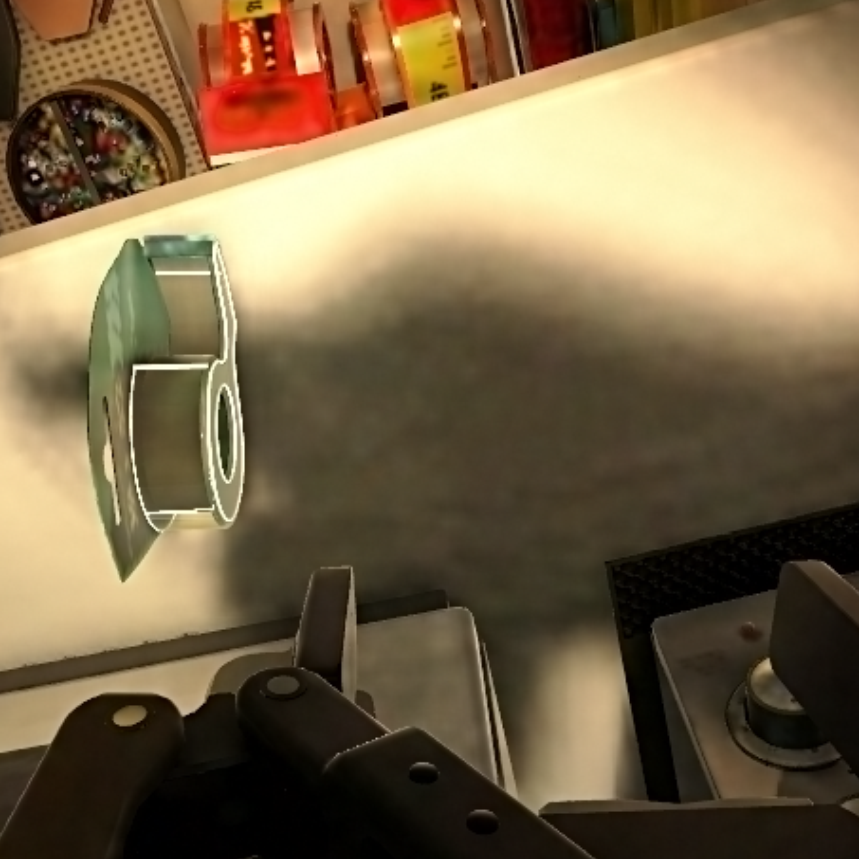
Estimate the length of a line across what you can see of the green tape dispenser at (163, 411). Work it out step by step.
Physical size ≈ 9.3 cm
Edges: (152, 235), (171, 530)
Size in pixels = √((171 − 152)² + (530 − 235)²) = 296 px
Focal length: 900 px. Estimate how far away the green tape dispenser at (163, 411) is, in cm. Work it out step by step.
Depth = focal length × physical size / size in pixels = 900 × 9.3 / 296 = 28.3 cm
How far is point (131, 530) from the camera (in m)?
0.258
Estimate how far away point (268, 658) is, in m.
0.131
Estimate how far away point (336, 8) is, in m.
0.439
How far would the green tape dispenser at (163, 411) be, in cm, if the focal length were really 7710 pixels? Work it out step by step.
Depth = focal length × physical size / size in pixels = 7710 × 9.3 / 296 = 242.2 cm
